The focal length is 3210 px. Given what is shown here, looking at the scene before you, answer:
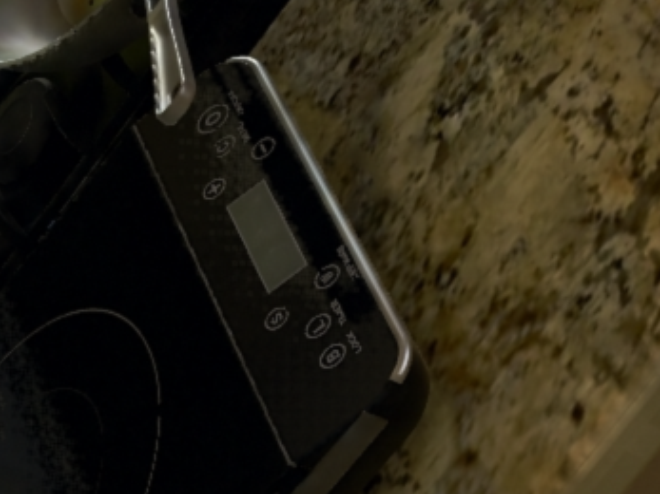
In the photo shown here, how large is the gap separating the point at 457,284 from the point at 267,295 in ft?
0.296

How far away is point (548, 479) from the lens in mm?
1394

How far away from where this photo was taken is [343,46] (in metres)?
1.658

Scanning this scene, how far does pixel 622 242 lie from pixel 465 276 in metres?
0.104

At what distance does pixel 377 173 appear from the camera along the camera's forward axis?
5.209 ft

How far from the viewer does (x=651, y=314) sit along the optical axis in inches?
54.60

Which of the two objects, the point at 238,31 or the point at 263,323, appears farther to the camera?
the point at 238,31

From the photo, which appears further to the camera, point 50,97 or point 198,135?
point 50,97

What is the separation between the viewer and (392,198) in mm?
1569

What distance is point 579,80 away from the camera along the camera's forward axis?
1.493m

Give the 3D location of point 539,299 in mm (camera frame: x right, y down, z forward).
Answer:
(94, 24, 1450)

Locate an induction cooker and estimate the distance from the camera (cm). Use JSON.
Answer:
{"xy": [259, 390], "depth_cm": 147.5}

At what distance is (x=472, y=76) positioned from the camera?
5.116 ft

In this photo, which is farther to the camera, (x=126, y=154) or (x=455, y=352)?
(x=126, y=154)

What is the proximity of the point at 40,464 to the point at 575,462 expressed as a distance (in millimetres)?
323

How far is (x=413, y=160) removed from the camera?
1569 millimetres

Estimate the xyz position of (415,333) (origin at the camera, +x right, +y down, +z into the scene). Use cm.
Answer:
(4.0, 4.1, 151.1)
